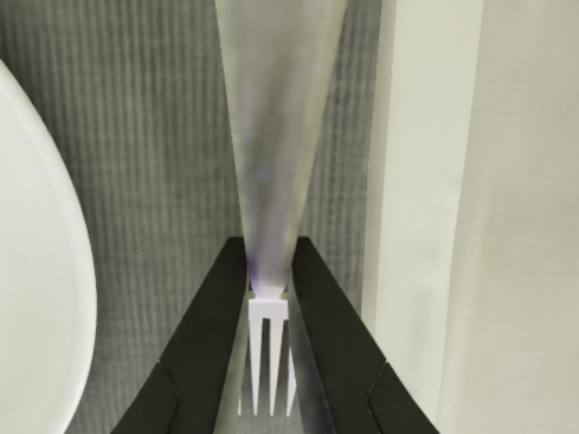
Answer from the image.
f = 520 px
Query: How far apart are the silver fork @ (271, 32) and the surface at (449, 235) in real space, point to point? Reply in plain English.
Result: The surface at (449, 235) lies at a distance from the silver fork @ (271, 32) of about 12.9cm.
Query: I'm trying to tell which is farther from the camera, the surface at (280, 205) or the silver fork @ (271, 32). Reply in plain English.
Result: Depth comparison of the surface at (280, 205) and the silver fork @ (271, 32): the farther is the surface at (280, 205).
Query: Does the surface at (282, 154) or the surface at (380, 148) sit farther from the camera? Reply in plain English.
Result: Ranking the surface at (282, 154) and the surface at (380, 148) by depth, the farther comes out as the surface at (380, 148).
